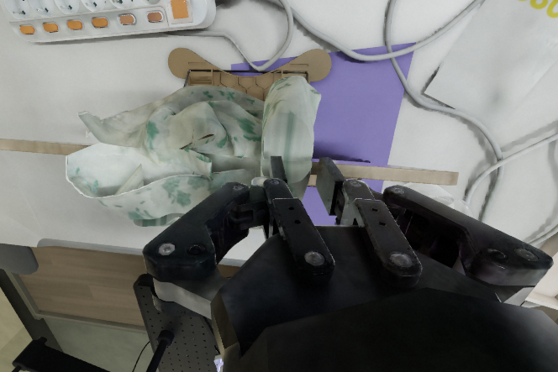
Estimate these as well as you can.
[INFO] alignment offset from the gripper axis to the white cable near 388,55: right 15 centimeters / up 6 centimeters
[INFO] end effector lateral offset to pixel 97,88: left 30 centimeters
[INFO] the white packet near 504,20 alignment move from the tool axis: right 29 centimeters / up 10 centimeters
